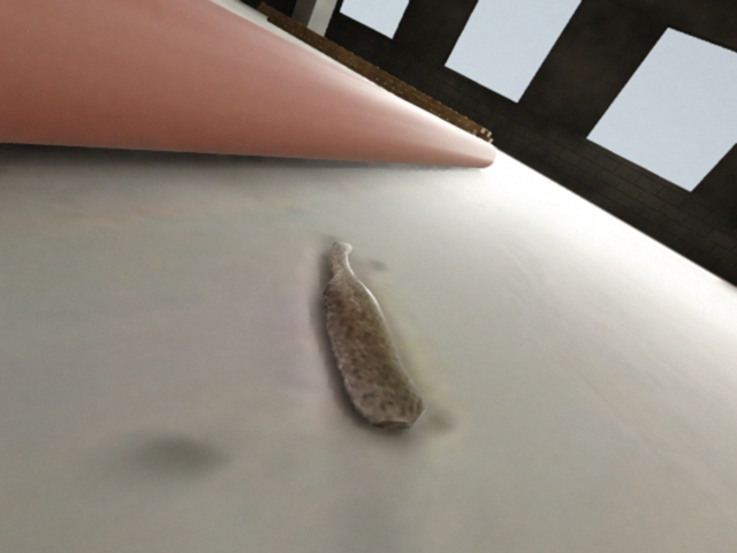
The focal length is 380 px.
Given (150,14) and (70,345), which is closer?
(70,345)

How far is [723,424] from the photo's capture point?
20.2 cm

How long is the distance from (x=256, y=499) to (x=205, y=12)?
14.5cm

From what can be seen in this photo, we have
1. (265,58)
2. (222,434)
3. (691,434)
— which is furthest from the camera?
(691,434)

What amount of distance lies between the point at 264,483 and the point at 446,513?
0.124 feet

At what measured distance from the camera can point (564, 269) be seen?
1.160ft

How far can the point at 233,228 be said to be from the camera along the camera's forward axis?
0.424 ft

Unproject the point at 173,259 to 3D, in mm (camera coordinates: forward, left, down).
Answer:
(101, 52, -4)

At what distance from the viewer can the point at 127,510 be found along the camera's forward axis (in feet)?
0.17

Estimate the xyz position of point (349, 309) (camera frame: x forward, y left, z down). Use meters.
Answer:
(0.110, 0.006, 0.010)

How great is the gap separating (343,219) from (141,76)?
10.0 centimetres

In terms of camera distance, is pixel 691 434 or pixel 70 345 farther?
pixel 691 434

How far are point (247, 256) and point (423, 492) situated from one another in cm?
8.2

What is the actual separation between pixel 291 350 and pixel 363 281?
5.4 centimetres

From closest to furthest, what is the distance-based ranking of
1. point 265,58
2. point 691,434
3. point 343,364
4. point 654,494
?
point 343,364 → point 654,494 → point 265,58 → point 691,434

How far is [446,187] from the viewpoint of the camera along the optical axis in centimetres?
42.2

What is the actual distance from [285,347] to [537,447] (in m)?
0.08

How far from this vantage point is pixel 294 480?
67 mm

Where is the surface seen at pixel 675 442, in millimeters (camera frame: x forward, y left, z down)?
(155, -126, 68)

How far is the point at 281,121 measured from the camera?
0.17 meters

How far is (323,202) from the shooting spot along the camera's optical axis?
19.3cm

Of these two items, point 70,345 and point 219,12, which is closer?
point 70,345

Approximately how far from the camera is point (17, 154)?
0.11 metres
